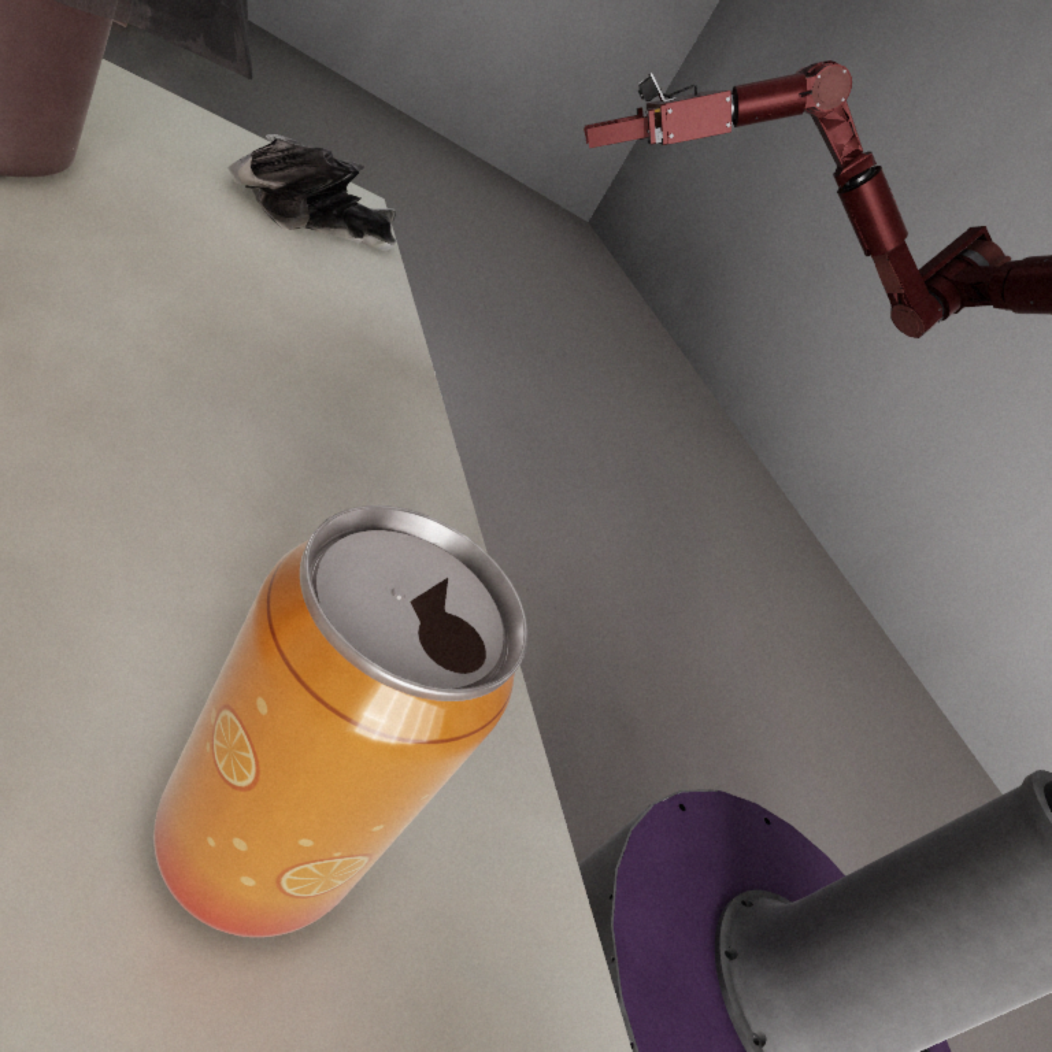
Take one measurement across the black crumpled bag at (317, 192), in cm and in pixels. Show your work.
Actual span ≈ 16.3 cm
Opposite edges: (228, 166), (395, 216)
Span in the image = √((395 − 228)² + (216 − 166)²) = 174 px
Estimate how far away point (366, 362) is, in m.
0.476
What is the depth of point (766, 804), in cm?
161.6
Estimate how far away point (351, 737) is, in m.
0.136
